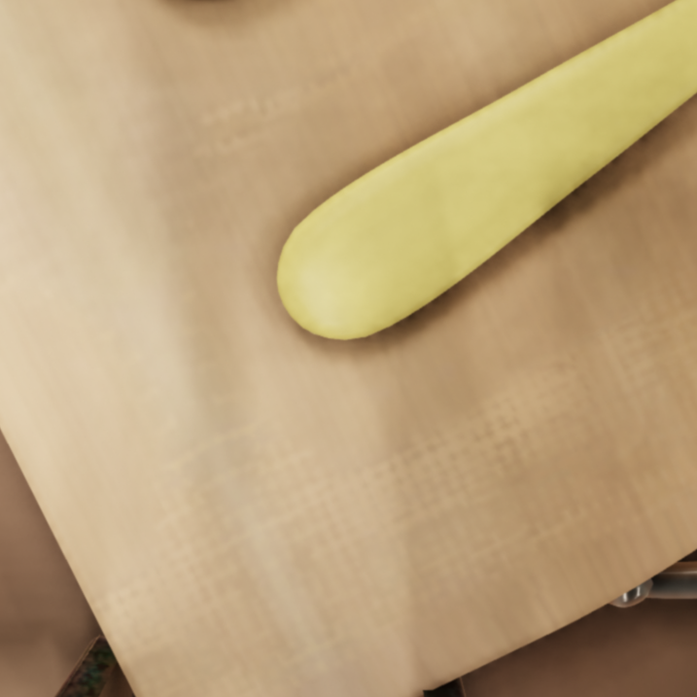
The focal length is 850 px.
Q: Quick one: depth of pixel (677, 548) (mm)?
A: 139
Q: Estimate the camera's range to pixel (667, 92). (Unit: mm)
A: 128
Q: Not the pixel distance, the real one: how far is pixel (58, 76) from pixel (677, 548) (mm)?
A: 126
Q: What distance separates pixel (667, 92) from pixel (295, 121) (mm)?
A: 57
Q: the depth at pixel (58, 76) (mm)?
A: 136
